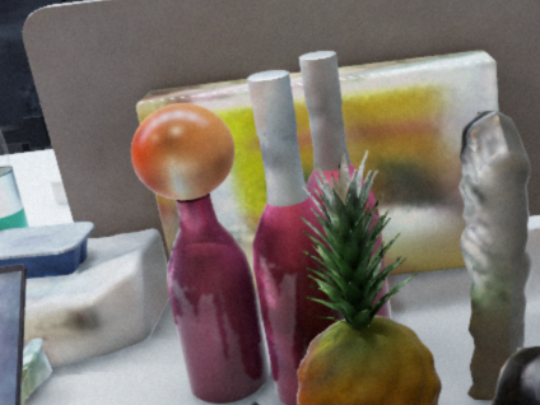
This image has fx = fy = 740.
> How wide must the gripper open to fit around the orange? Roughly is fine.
About 8 cm.
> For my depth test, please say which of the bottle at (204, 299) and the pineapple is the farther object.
The bottle.
